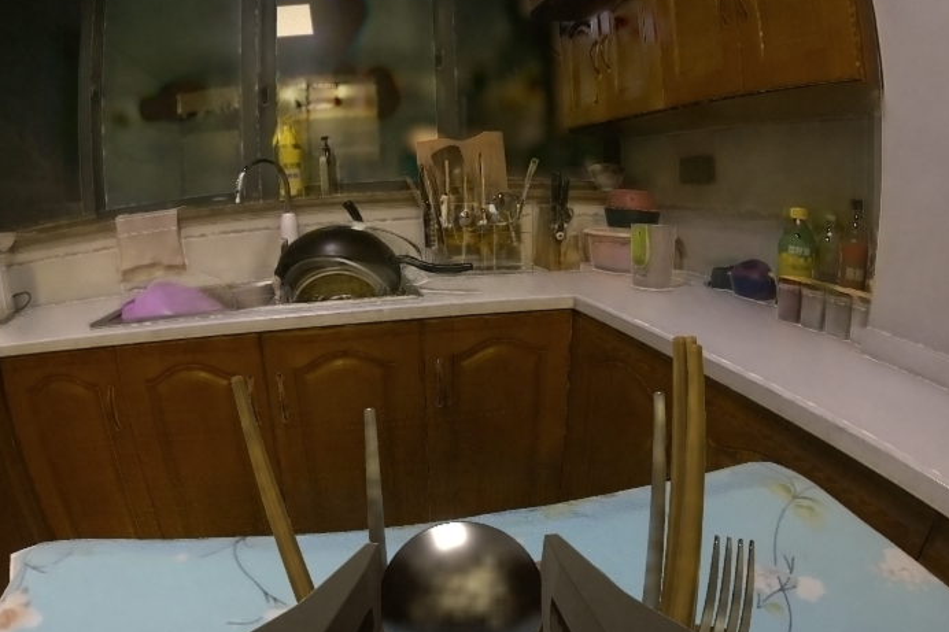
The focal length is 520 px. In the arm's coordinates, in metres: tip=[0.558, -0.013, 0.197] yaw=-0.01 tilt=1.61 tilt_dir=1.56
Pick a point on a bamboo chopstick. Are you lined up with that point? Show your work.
Bamboo chopstick: pixel (288, 538)
Going straight down, the gripper lands: below the image
Gap right in the image ≈ -0.051 m
Gap up in the image ≈ 0.028 m
Image right, in the arm's axes = (cos(yaw), sin(yaw)) = (cos(-0.01), sin(-0.01)) = (1.000, -0.010)
Image up, in the arm's axes = (-sin(yaw), cos(yaw)) = (0.010, 1.000)
Move = gap right × image right + gap up × image up = -0.051 × (1.000, -0.010) + 0.028 × (0.010, 1.000) = (-0.051, 0.029) m
Goal = tip + move = (0.558, -0.013) + (-0.051, 0.029) = (0.507, 0.016) m
Distance to move = √((-0.051)² + 0.029²) = 0.059 m
Lined up (within 0.02 m)? 0.059 ≥ 0.02, so no
